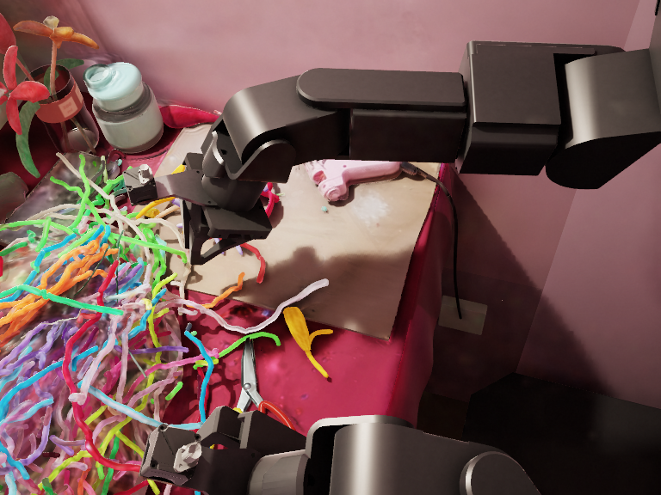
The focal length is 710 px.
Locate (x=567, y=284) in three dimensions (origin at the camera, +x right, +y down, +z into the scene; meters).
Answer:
(0.348, 0.054, 1.047)

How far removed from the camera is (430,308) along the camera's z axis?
874 millimetres

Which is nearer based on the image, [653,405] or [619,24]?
[619,24]

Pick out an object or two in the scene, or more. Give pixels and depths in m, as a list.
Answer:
- artificial flowers (25,88): 0.788 m
- round container (120,134): 0.917 m
- clear vase (55,114): 0.885 m
- light blue strand (130,410): 0.634 m

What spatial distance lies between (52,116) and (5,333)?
33.2 cm

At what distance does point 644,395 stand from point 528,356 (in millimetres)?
210

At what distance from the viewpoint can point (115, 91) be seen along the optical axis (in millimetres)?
879

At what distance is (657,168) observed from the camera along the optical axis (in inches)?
32.01

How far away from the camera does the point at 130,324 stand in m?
0.693

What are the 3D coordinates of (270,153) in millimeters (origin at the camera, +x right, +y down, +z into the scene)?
(-52, -83, 626)

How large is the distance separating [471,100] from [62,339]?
440mm

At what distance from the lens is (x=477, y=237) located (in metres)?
1.023

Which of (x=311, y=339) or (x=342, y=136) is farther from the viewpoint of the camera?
(x=311, y=339)

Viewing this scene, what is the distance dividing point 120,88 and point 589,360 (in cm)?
86.0

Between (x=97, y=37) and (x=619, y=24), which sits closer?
(x=619, y=24)

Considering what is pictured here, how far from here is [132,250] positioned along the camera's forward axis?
2.774 ft

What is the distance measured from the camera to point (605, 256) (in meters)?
0.969

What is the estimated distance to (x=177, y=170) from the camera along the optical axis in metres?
0.912
